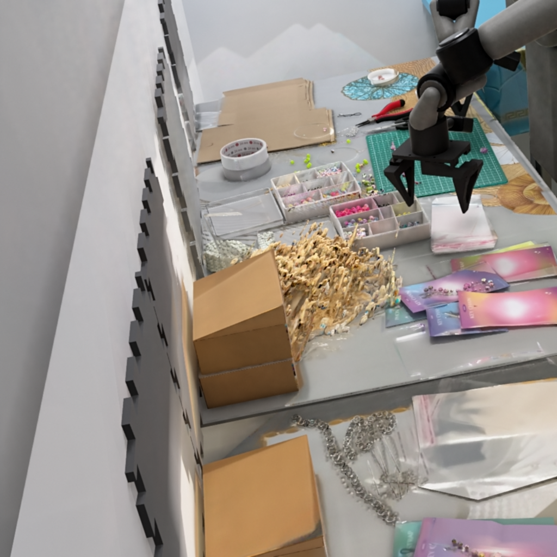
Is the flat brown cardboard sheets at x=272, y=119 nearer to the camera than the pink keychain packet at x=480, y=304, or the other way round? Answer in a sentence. The nearer one is the pink keychain packet.
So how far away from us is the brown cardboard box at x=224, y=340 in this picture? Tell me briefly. Estimated at 1.26 m.
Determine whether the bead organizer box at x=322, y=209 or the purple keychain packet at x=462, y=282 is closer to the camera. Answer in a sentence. The purple keychain packet sits closer.
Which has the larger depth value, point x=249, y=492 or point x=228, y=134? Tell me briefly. Probably point x=228, y=134.
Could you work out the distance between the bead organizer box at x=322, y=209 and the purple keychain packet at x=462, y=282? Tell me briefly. Looks like 0.35 m.
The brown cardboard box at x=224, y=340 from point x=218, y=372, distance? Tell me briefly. 0.05 m
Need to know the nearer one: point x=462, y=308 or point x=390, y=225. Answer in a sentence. That would be point x=462, y=308.
